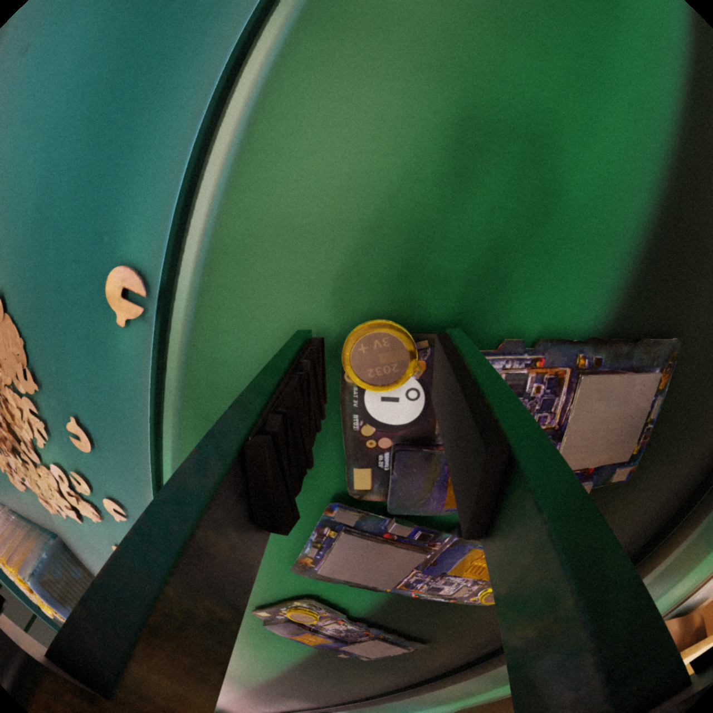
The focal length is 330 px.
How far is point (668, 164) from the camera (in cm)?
6.5
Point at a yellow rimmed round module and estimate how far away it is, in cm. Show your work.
Position in the image: (384, 350)
Endpoints: (347, 337), (412, 374)
Size in pixels = √((412 - 347)² + (374 - 337)²) = 75 px
True size ≈ 2.1 cm
Depth = focal length · true size / size in pixels = 330 · 2.1 / 75 = 9.2 cm
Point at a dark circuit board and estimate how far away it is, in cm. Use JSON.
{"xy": [367, 557], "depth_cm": 13.0}
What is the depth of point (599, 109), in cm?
6.3
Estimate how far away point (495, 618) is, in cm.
17.4
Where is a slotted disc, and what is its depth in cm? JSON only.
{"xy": [122, 273], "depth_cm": 8.5}
